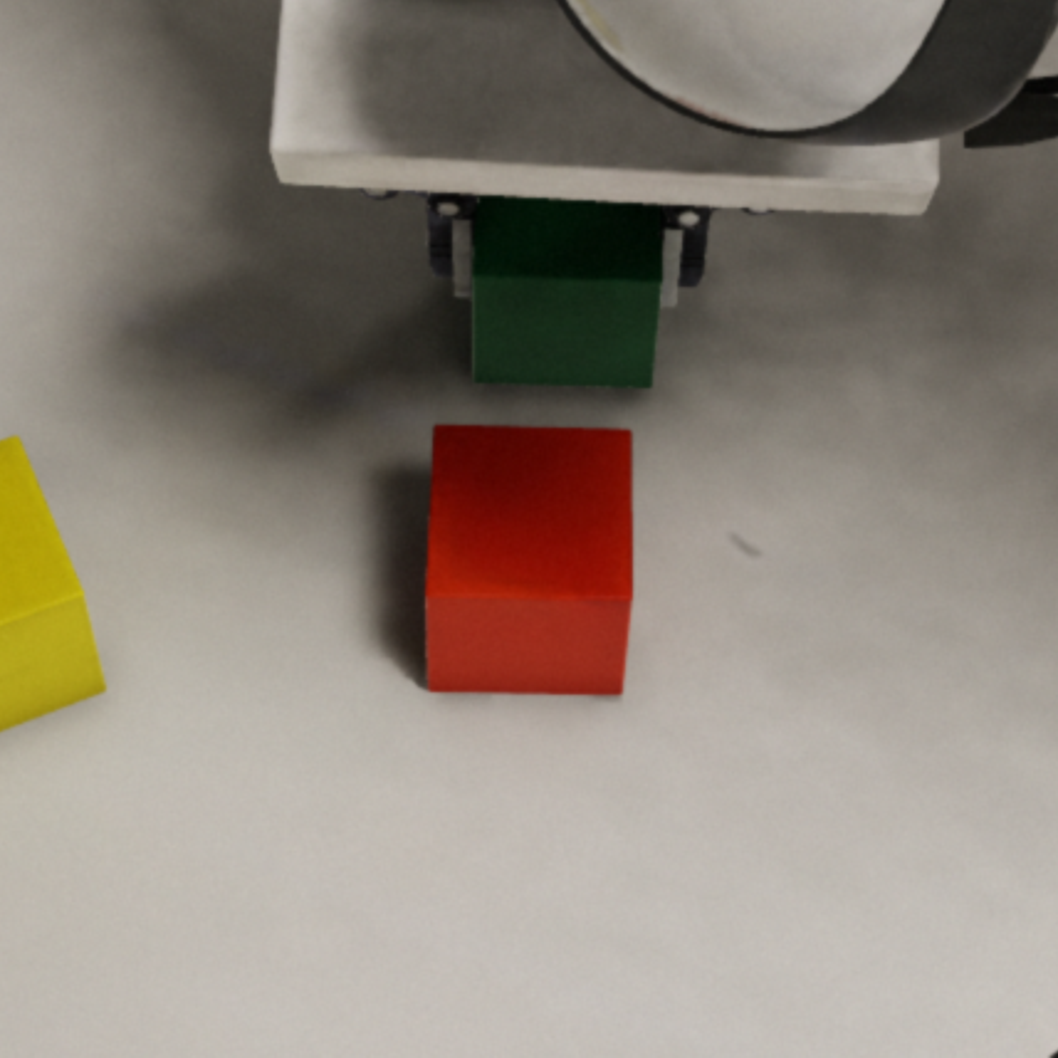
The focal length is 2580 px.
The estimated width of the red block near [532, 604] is 4.9 centimetres.
